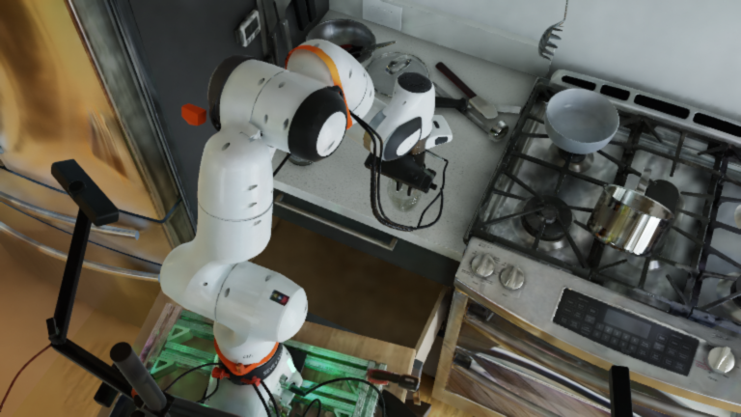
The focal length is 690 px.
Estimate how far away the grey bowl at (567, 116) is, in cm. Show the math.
Real size: about 18.3 cm
Edge pixels: (544, 121), (619, 121)
Size in pixels = 619 - 544 = 75 px
Distance from the camera = focal length * real size / size in pixels = 690 * 18.3 / 75 = 168.4 cm
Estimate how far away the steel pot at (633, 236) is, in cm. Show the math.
Real size: about 15.2 cm
Edge pixels: (602, 191), (665, 229)
Size in pixels = sqrt((665 - 602)^2 + (229 - 191)^2) = 74 px
Distance from the camera = focal length * real size / size in pixels = 690 * 15.2 / 74 = 141.7 cm
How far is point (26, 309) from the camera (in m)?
2.500
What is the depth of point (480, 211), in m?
1.619
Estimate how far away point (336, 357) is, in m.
1.442
